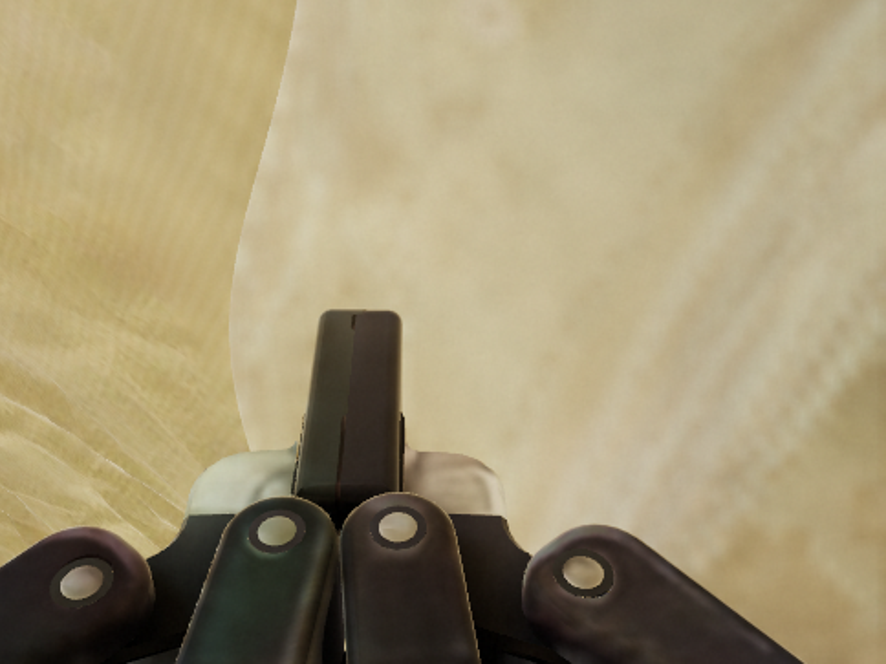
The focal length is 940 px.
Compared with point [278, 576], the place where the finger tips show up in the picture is higher.
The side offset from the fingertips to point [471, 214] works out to 2cm right.
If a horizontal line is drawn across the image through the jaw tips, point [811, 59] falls above it.
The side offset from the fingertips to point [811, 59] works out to 6cm right.
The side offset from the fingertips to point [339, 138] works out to 1cm left.
